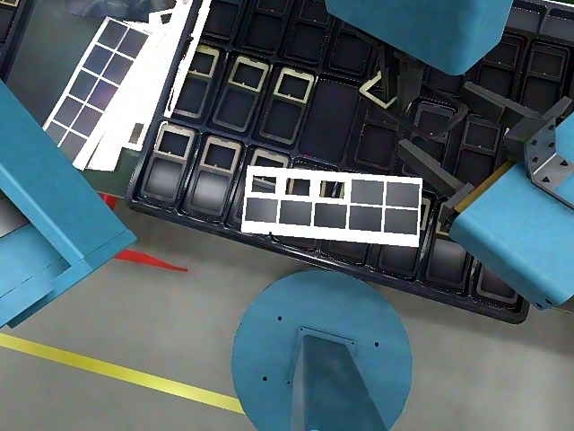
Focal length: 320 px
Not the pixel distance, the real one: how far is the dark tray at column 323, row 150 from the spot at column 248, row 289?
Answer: Measured point to point, the dark tray at column 323, row 150 and the spot at column 248, row 289 are 0.983 m apart.
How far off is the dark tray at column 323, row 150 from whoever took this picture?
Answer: The camera is separated from the dark tray at column 323, row 150 by 0.432 m.
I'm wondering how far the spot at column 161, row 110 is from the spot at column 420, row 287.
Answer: Measured in 3D, the distance from the spot at column 420, row 287 to the spot at column 161, row 110 is 0.406 m.
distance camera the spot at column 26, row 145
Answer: Judging by eye, the spot at column 26, row 145 is 0.137 m from the camera.
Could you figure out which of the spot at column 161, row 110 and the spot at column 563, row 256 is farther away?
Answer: Depth comparison of the spot at column 161, row 110 and the spot at column 563, row 256: the farther is the spot at column 161, row 110.
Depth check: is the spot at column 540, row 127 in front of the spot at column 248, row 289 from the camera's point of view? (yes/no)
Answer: Yes
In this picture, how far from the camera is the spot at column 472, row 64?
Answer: The depth of the spot at column 472, row 64 is 0.221 m.
